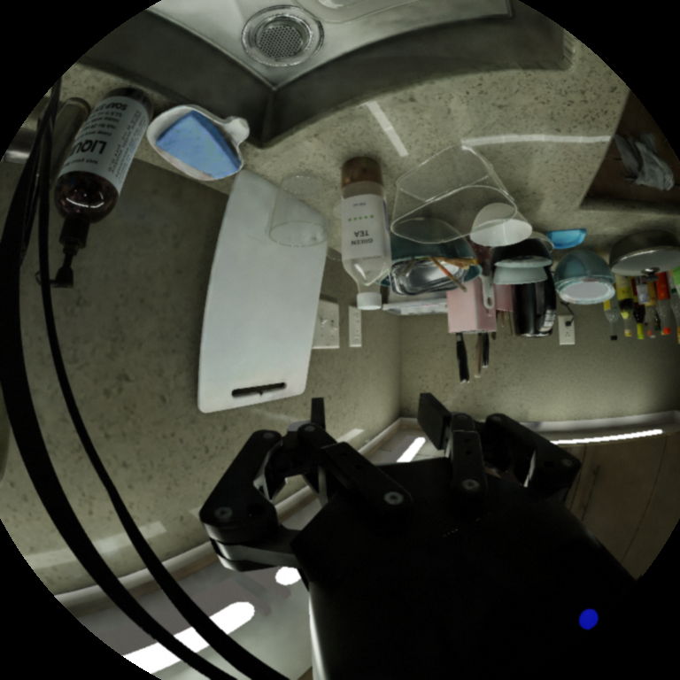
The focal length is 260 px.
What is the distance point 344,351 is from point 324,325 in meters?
0.12

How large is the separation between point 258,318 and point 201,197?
22.1 cm

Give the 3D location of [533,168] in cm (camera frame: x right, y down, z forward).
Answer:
(29.6, -26.2, 26.7)

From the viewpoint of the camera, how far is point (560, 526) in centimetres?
2.8

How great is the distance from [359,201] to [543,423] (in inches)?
42.56

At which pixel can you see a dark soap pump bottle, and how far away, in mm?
[88, 190], 122 mm

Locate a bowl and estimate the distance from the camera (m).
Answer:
(598,265), 0.436 m

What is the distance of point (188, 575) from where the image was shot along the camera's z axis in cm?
25.5

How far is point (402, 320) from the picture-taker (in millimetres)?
1166

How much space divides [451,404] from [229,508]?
1121 millimetres

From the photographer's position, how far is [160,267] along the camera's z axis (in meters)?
0.29

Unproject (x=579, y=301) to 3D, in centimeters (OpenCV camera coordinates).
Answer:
(76.2, -12.2, 59.2)

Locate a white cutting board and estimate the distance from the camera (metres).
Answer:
[258,300], 0.398 metres

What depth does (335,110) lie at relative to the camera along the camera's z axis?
0.23 meters

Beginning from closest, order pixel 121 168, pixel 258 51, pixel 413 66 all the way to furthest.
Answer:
pixel 121 168, pixel 413 66, pixel 258 51

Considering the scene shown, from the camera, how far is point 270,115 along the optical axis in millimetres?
285

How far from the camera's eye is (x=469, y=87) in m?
0.16

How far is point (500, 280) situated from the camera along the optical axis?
1.751ft

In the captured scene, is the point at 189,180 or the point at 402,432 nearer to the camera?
the point at 189,180

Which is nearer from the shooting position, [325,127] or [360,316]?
[325,127]

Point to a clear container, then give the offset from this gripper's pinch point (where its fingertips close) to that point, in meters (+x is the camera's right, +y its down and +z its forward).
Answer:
(442, 209), offset (0.162, -0.276, 0.240)

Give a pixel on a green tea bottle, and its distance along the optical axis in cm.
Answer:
(357, 228), 30.4 cm

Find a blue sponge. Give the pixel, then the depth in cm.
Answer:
(189, 135), 19.7 cm
